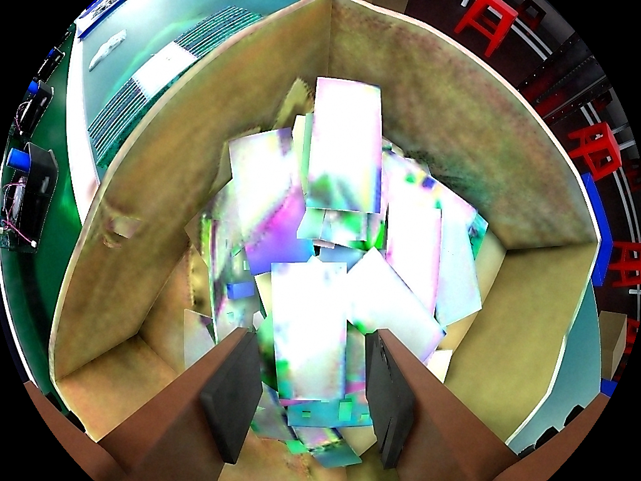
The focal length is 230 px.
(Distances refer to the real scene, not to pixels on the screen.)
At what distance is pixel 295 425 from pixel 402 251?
4.07 inches

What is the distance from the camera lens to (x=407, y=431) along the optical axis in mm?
32

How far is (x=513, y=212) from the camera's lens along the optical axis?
0.307 feet

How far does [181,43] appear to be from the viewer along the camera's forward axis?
0.113m

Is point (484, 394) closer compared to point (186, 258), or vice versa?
point (484, 394)

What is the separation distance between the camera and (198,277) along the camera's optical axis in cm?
11.7

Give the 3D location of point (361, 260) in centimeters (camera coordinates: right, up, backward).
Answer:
(1.6, -0.8, -8.5)

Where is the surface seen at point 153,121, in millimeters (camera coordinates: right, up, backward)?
(-47, 34, -46)

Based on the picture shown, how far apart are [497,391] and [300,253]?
11.6cm

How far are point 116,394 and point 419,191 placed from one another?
0.607 feet

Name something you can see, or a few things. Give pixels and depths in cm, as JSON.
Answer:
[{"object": "loose board", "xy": [320, 366], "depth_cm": 7.8}]

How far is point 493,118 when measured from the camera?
0.064 meters

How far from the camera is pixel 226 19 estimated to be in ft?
0.376

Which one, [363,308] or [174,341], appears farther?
[174,341]

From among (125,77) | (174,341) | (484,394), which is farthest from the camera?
(125,77)

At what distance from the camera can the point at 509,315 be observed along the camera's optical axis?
0.091m

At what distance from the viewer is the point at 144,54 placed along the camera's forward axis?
5.48 inches
